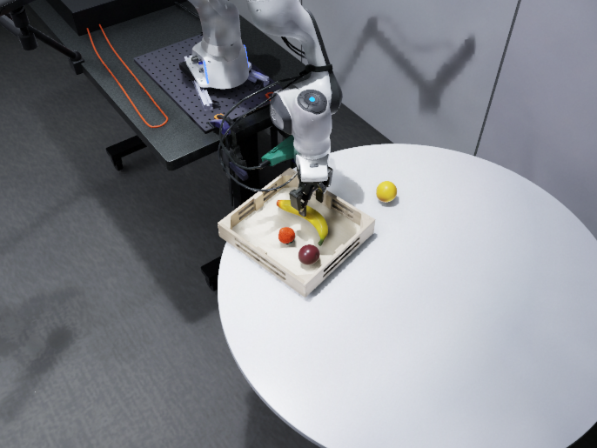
In this image, the depth of the point at (204, 114) is roughly 1.77 m.
Given the point at (312, 26) and the yellow banana near (319, 224), the farther one from the lens is the yellow banana near (319, 224).
The point at (538, 303) lies at roughly 1.43 m from the camera.
Between the point at (420, 272) and the point at (217, 234), the one more in the foreground is the point at (420, 272).
The range from the camera to the point at (41, 286) is 2.37 m.
The depth at the point at (439, 128) is 2.60 m.
